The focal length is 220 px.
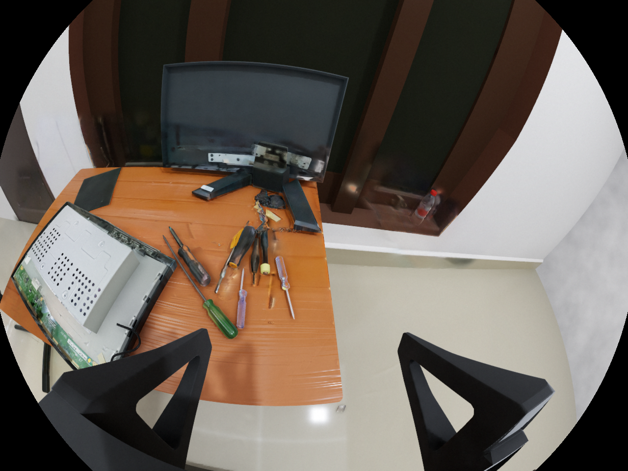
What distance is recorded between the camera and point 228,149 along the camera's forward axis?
42.4cm

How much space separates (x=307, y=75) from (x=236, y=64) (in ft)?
0.467

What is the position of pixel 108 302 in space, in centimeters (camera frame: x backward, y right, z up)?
(-20.1, -27.9, -9.1)

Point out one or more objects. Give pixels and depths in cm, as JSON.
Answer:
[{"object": "long green handled screwdriver", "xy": [214, 316], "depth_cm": 25.3}, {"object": "silver perforated metal shield", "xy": [104, 266], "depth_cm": 20.9}, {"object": "black handled screwdriver", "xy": [204, 279], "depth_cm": 27.9}, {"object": "orange black screwdriver", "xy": [248, 232], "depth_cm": 34.2}, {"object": "purple clear handled screwdriver", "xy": [242, 310], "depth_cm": 27.5}]

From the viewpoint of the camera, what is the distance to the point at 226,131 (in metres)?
0.401

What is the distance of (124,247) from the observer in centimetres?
23.7

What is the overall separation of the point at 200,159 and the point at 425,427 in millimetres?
534

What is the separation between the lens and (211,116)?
377 millimetres

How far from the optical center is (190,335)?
0.083 meters

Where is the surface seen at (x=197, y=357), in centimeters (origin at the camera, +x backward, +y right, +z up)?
(-8.4, -5.5, -5.8)

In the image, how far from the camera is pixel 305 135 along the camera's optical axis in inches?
16.69

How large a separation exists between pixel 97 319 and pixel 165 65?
46.3cm

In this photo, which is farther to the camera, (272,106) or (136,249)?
(272,106)

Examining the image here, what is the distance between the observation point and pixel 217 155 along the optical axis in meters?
0.421

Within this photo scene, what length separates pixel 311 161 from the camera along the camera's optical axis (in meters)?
0.460

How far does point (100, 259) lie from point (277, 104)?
41.0cm

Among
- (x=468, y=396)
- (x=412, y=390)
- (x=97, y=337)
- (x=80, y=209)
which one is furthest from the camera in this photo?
(x=80, y=209)

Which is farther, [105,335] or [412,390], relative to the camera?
[105,335]
